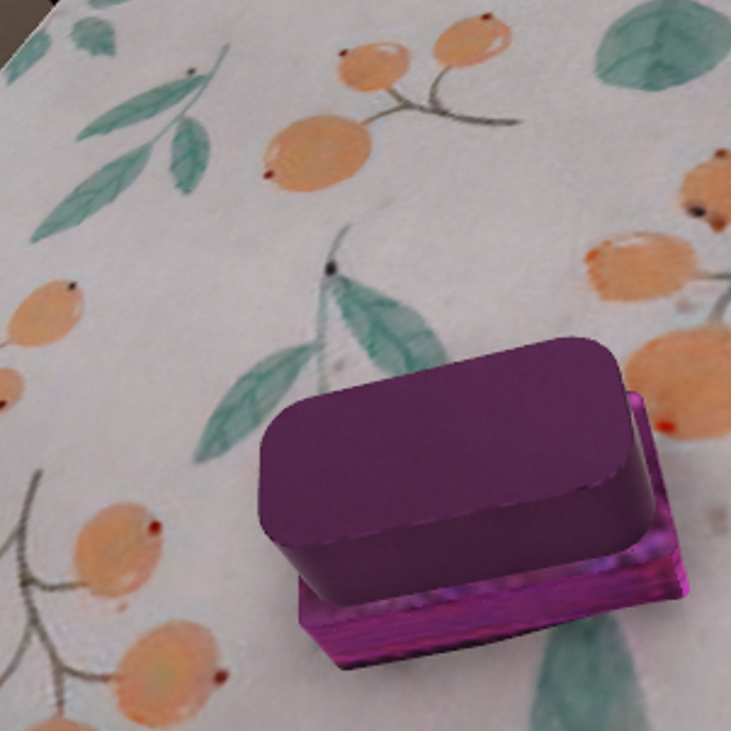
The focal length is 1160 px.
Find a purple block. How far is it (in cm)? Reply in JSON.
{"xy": [445, 503], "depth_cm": 17.2}
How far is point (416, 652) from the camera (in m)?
0.201
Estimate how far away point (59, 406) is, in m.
0.271
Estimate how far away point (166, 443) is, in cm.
25.5
